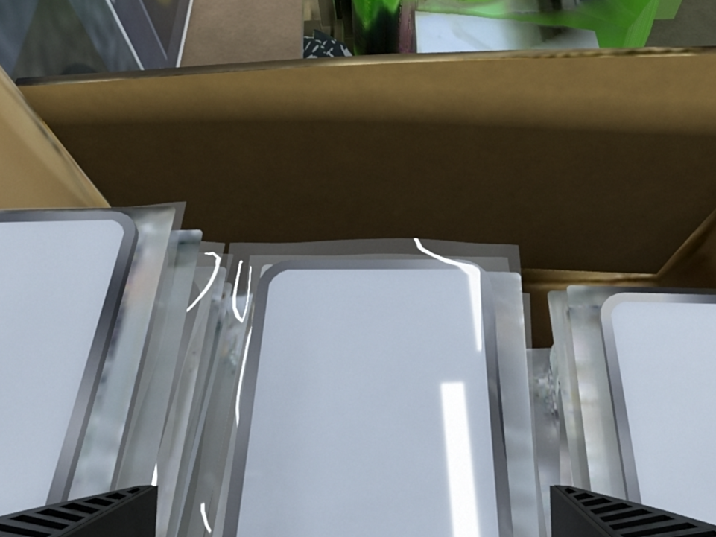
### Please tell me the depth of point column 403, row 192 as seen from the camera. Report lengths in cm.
35.1 cm

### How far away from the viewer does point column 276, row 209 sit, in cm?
37.4 cm

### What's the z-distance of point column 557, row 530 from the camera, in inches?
4.7 in

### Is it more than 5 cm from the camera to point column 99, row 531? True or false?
true

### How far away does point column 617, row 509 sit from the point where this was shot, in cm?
11.1 cm

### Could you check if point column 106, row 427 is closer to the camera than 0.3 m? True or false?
true

